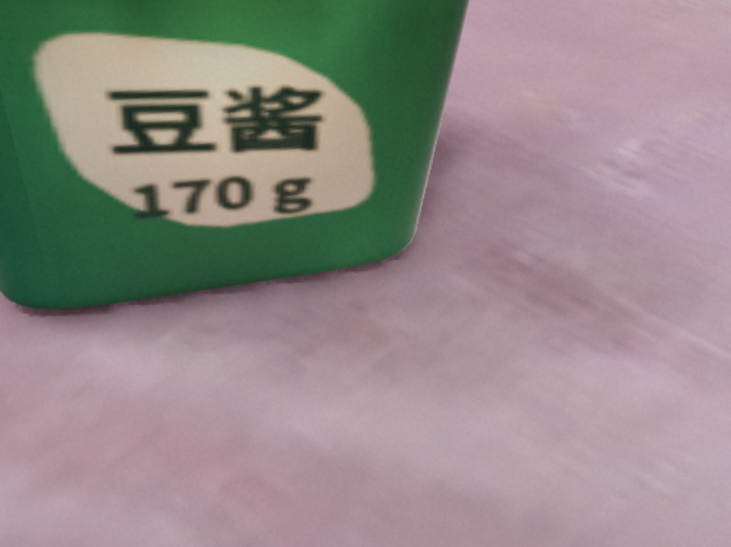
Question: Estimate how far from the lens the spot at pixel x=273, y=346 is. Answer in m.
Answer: 0.154 m

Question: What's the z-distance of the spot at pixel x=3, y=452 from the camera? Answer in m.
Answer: 0.134 m

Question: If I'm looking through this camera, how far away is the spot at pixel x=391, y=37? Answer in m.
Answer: 0.138 m

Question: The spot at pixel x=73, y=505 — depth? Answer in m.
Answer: 0.128 m

